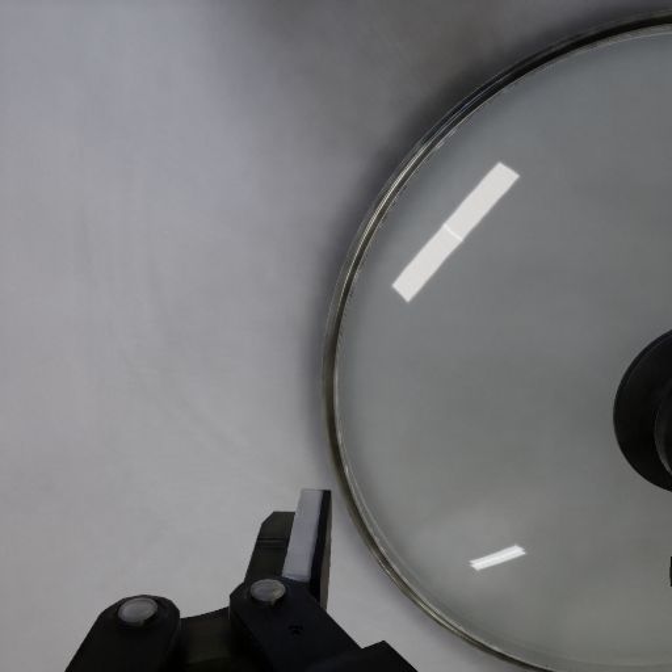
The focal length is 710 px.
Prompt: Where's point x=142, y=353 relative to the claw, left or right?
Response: Confirmed: left.

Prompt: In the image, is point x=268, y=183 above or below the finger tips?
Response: Point x=268, y=183 appears above the finger tips in the image.

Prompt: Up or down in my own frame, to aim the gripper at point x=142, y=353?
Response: For pointing at point x=142, y=353, the required vertical shift in the tool frame is up.

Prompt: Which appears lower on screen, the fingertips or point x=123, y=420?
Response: In the frame, the fingertips appear lower than point x=123, y=420.

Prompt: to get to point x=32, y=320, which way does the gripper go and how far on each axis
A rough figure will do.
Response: Go 15 cm to the left, 2 cm up and 10 cm forward.

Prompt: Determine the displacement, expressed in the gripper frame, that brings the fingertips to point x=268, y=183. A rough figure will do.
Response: Shift 6 cm to the left, 7 cm up and 10 cm forward.

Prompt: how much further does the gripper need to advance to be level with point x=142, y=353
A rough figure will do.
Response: About 10 cm.

